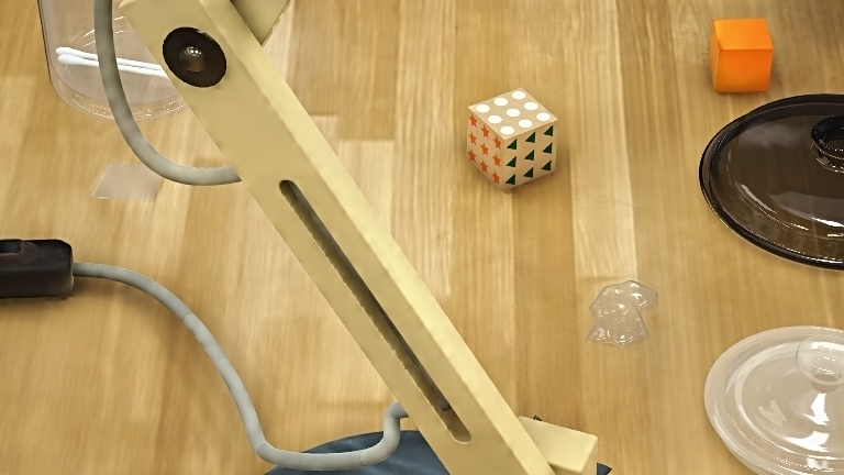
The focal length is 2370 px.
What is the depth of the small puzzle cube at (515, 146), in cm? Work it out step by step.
True size ≈ 4.1 cm
Edges: (497, 96), (528, 181)
Apparent size = √((528 − 497)² + (181 − 96)²) = 90 px
Distance = focal length × true size ÷ apparent size = 2370 × 4.1 ÷ 90 = 108.0 cm
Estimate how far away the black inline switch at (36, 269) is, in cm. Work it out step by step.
True size ≈ 2.5 cm
Edges: (36, 239), (36, 297)
Apparent size = 297 − 239 = 58 px
Distance = focal length × true size ÷ apparent size = 2370 × 2.5 ÷ 58 = 102.2 cm
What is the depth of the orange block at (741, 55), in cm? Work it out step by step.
True size ≈ 3.5 cm
Edges: (741, 18), (741, 92)
Apparent size = 92 − 18 = 74 px
Distance = focal length × true size ÷ apparent size = 2370 × 3.5 ÷ 74 = 112.1 cm
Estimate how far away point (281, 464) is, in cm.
86.2
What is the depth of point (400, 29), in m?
1.170
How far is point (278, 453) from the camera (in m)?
0.865
